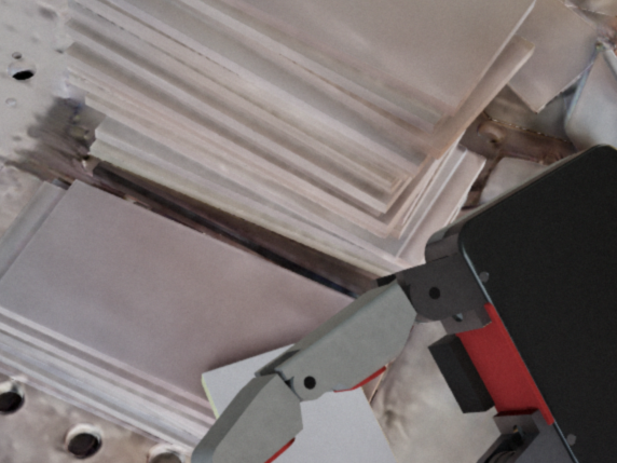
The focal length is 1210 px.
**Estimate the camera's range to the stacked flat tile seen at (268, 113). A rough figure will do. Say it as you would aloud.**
Thirty-two inches.

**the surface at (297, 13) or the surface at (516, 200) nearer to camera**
The surface at (516, 200).

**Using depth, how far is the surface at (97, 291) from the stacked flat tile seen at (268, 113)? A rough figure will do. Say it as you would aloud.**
Seven inches.

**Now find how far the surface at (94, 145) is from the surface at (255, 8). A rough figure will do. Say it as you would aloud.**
Eight inches.

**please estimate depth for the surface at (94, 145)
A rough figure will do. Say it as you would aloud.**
Thirty-seven inches.

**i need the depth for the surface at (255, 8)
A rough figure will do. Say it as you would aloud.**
Thirty-one inches.

